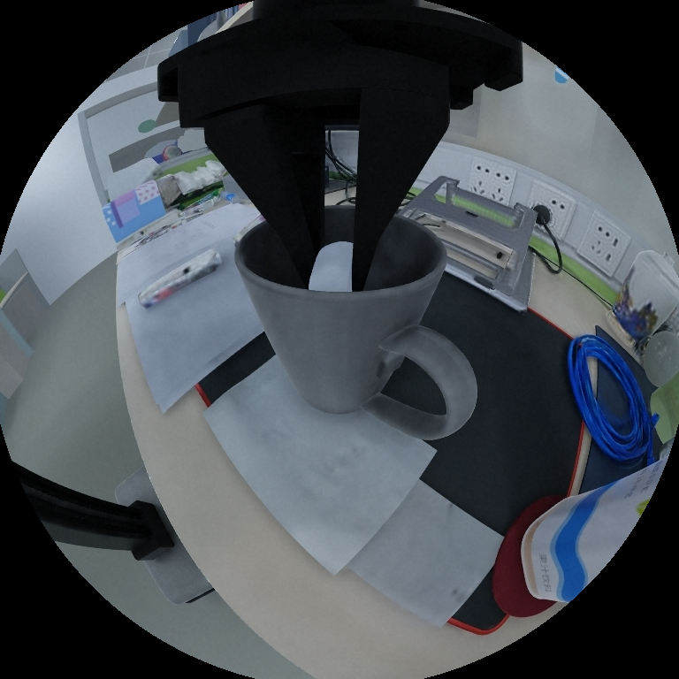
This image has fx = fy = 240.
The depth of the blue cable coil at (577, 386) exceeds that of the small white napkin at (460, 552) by 52 millimeters.
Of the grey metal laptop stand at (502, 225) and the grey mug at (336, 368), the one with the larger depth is the grey metal laptop stand.
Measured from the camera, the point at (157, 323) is 202 millimeters away.
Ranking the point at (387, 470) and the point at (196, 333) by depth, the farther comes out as the point at (196, 333).
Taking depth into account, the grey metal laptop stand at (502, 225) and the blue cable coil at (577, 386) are 288 millimeters apart.
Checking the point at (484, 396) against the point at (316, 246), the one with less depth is the point at (316, 246).
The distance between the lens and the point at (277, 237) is 111 millimeters.
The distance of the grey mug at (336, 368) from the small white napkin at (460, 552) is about 124 millimeters.
